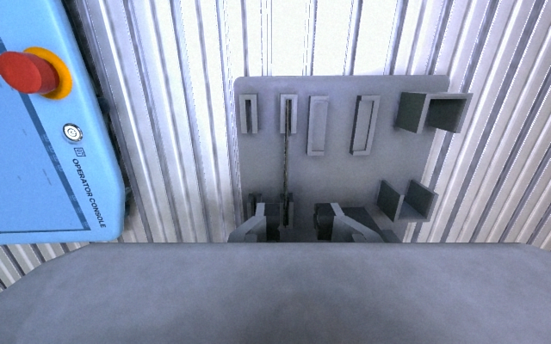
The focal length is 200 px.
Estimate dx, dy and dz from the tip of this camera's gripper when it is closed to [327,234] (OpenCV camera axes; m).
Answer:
(0.017, 0.011, -0.016)

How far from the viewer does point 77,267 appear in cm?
7.1

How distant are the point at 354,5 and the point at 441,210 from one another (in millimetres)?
257

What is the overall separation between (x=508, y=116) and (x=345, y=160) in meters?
0.175

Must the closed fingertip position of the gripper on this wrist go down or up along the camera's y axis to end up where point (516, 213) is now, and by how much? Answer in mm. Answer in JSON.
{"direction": "down", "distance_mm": 29}

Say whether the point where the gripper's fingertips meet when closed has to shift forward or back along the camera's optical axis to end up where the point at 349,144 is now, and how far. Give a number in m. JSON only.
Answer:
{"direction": "forward", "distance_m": 0.081}

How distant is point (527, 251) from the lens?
0.259 ft

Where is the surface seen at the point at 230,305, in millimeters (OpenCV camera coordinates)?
(-13, 39, 60)

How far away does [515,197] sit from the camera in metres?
0.253

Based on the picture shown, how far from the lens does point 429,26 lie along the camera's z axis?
184 millimetres

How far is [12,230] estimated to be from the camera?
223 millimetres

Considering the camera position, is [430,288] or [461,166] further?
[461,166]

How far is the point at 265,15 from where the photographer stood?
0.622 feet

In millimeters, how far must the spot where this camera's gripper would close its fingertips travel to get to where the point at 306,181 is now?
102

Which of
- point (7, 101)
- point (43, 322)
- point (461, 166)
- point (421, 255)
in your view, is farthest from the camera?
point (461, 166)

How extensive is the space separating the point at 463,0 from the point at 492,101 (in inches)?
4.05

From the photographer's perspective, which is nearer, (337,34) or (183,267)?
(183,267)

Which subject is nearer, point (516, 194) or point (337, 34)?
point (337, 34)

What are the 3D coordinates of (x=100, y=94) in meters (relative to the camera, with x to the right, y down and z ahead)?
(-0.176, -0.078, 0.204)

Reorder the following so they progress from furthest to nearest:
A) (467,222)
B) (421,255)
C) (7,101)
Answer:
(467,222)
(7,101)
(421,255)

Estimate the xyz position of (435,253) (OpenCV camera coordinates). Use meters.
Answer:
(0.061, 0.031, 0.078)

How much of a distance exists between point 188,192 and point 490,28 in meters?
0.346

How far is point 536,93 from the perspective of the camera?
0.677 ft

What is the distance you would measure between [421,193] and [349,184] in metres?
0.073

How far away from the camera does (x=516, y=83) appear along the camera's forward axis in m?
0.203

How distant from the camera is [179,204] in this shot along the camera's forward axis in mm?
254

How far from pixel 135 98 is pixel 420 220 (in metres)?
0.318
